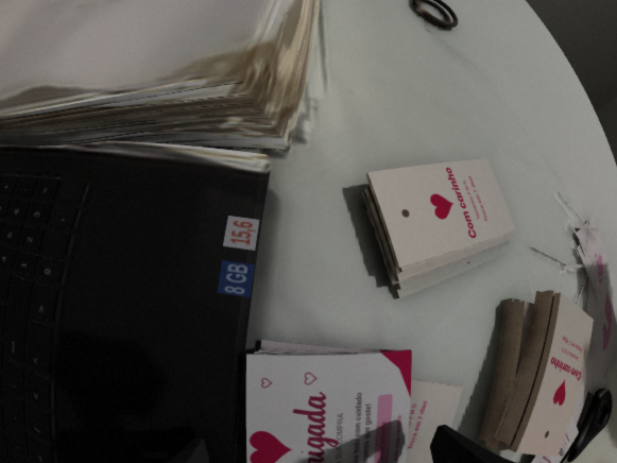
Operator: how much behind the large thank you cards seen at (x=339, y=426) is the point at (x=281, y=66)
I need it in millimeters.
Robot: ~48 mm
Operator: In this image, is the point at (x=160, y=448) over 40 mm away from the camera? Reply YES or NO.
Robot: YES
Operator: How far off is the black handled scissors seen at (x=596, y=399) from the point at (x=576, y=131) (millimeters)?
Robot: ~293 mm
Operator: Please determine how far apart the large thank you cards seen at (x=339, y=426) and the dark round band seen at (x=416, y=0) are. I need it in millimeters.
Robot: ~358 mm
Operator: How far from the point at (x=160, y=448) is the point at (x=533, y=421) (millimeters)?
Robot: ~178 mm
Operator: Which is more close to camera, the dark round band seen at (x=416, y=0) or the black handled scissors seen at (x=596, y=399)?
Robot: The black handled scissors
